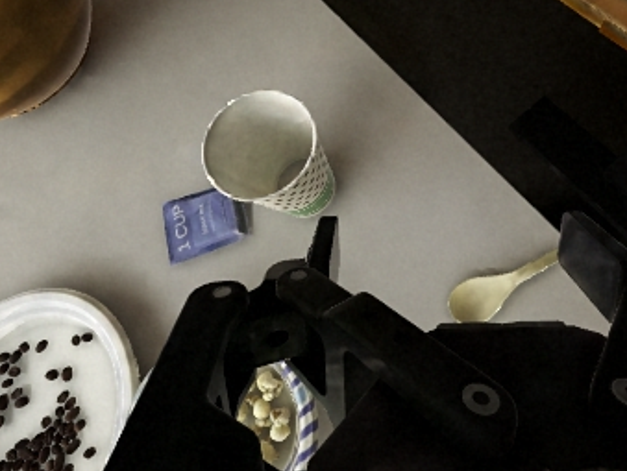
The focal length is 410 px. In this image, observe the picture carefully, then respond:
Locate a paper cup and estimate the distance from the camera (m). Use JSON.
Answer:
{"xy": [254, 159], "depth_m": 0.375}

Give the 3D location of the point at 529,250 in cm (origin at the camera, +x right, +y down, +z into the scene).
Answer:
(19.2, 1.2, 34.0)

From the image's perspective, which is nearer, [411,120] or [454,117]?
[411,120]

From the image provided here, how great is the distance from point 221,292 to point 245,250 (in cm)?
31.1

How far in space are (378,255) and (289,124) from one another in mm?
142

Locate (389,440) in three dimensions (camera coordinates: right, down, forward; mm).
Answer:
(14, 33, 74)

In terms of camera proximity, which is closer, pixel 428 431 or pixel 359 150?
pixel 428 431

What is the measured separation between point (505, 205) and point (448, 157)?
0.070 meters

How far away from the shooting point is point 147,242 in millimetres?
452

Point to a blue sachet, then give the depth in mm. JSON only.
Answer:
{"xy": [217, 222], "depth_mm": 423}

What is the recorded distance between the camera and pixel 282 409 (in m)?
0.376

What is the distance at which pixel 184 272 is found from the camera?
0.434m

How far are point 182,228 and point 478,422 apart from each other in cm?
39.9

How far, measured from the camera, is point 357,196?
1.298 feet

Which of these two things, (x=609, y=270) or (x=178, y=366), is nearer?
(x=178, y=366)

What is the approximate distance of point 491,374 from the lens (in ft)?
0.270

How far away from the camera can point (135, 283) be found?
1.465 feet

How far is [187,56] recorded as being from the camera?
1.607ft

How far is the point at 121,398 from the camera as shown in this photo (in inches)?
16.11
